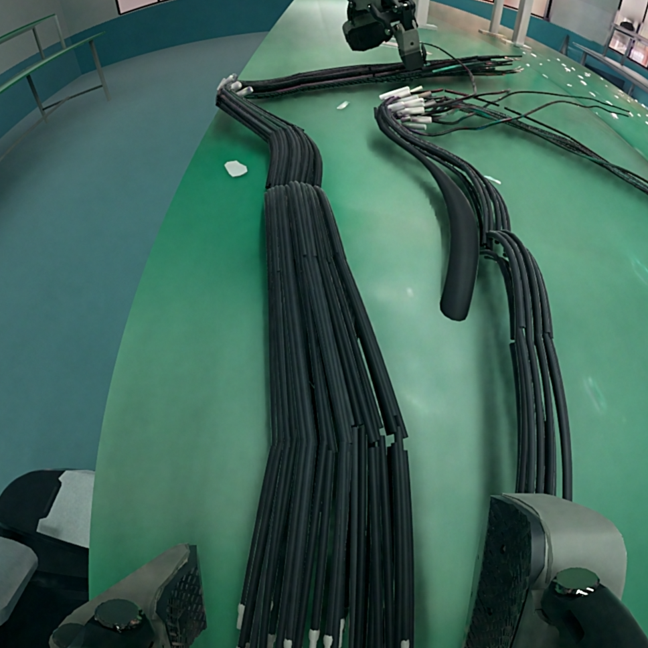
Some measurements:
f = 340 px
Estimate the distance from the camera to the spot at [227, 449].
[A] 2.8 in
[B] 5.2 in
[B]

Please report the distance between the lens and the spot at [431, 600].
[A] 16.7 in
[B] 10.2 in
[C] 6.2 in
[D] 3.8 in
[D]

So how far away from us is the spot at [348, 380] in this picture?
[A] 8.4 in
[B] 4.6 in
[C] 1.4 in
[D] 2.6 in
[B]

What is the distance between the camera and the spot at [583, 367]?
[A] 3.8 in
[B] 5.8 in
[B]

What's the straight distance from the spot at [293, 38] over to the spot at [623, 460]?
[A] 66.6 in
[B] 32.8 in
[B]

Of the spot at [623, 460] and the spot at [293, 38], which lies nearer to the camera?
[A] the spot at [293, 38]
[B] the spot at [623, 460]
[B]

